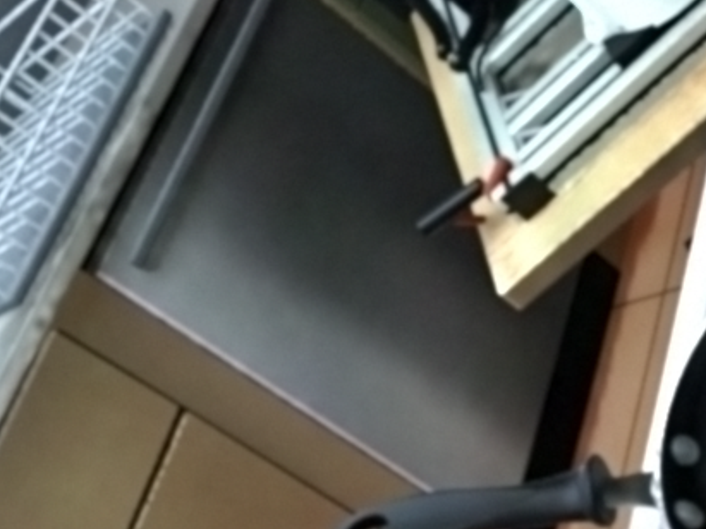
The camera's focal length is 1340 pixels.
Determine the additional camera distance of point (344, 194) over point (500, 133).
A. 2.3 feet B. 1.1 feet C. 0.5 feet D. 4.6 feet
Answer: A. 2.3 feet
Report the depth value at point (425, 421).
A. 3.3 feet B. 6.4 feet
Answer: B. 6.4 feet
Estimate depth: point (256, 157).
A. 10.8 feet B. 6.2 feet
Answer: B. 6.2 feet
